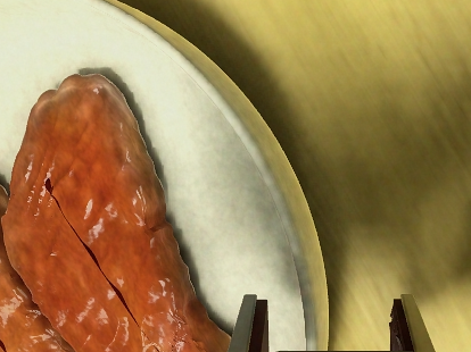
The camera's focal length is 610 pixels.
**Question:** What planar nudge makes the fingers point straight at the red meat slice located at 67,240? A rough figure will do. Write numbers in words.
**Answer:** Left by three inches, then up by zero inches

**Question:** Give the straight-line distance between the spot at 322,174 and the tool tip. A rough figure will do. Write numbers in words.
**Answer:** Two inches

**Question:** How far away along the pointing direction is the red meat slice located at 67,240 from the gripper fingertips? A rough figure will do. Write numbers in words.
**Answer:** Two inches

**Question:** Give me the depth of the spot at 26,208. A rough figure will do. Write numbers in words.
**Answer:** Eight inches

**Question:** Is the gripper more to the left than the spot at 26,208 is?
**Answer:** No

